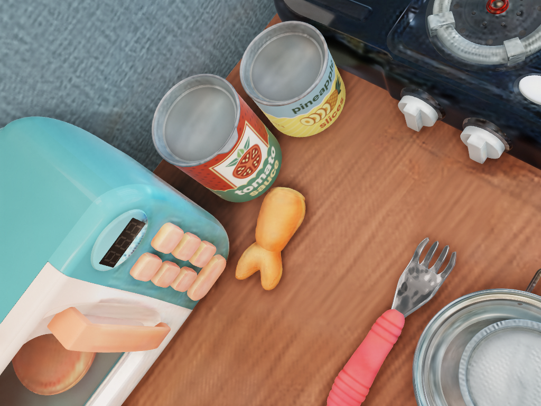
**Question:** What's the z-distance of the tomato sauce can near [195, 122] from the camera? Give it in m.
**Answer:** 0.363m

**Question:** How far is the surface at [409, 135] away from the stove knob near [417, 117]? Give it in m.
**Answer:** 0.027m

**Question:** please estimate depth for the orange toy near [279, 214]
Give it in m.
**Answer:** 0.380m

**Question:** Could you estimate how far the red handled fork near [411, 282] is from the camera? Give it in m.
**Answer:** 0.351m

**Question:** Depth of the stove knob near [417, 117] from the viewer? Give it in m.
**Answer:** 0.361m

**Question:** What distance separates the surface at [419, 374] from the camera? Give it in m.
**Answer:** 0.312m

**Question:** Compared with the surface at [397, 174], is the surface at [119, 157] closer to the camera? Write 1 for yes and 0 for no.
**Answer:** 1

